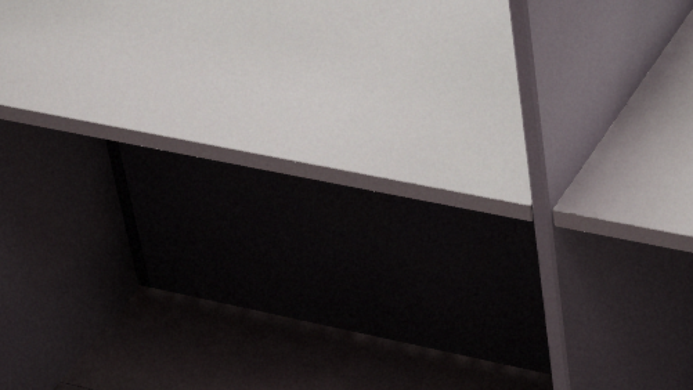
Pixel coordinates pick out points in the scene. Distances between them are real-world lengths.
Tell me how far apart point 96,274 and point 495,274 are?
0.67m

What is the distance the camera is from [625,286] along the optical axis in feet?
11.49

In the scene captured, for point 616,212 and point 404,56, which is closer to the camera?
point 616,212

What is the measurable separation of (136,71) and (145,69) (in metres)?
0.01

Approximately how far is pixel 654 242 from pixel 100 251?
53.58 inches

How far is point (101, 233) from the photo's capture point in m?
4.30

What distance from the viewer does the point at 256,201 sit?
13.760 ft

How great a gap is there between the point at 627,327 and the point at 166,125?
2.147 ft

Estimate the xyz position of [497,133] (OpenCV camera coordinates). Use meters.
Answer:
(0.187, -0.076, 3.359)

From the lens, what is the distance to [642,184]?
3233 millimetres

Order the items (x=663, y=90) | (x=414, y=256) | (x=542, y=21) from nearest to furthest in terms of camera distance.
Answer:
(x=542, y=21)
(x=663, y=90)
(x=414, y=256)

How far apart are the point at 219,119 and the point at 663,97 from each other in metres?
0.57

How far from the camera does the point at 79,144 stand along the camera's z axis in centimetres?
419.5

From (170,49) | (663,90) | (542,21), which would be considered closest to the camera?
(542,21)

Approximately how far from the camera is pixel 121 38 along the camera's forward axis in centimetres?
365.8

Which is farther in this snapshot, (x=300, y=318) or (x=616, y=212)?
(x=300, y=318)

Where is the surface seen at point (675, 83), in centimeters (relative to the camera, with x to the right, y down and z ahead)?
(41.4, -14.0, 339.5)

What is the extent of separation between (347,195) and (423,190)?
803mm

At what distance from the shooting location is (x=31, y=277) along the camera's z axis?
13.578 feet

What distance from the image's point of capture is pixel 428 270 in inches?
161.74

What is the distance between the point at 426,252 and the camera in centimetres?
408.7

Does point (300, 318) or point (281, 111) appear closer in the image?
point (281, 111)

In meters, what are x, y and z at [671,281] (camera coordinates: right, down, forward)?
(0.440, 0.117, 3.657)
